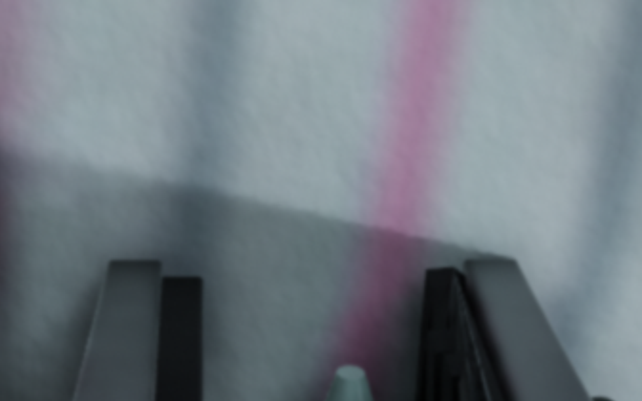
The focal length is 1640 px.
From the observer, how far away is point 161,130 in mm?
114

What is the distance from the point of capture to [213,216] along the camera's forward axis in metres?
0.117

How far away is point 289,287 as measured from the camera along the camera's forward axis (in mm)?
120

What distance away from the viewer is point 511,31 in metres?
0.114

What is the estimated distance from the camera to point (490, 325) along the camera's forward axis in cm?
11.0

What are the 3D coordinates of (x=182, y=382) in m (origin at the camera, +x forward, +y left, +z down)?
(0.103, 0.009, 0.011)

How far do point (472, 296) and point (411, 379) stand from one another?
1.1 cm

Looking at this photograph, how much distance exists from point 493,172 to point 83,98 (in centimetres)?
3.0

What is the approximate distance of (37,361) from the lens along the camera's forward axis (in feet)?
0.396

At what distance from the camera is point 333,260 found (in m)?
0.119

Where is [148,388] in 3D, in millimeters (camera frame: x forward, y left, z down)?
(101, 11, 12)

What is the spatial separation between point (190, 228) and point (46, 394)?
0.68 inches

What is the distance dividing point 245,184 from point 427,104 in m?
0.014

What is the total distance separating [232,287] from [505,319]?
21mm

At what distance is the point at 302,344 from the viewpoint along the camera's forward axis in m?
0.122

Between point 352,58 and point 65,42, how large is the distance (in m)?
0.020

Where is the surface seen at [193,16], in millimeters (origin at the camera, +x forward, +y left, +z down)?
(111, 9, -13)

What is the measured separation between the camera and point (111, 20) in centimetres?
11.1
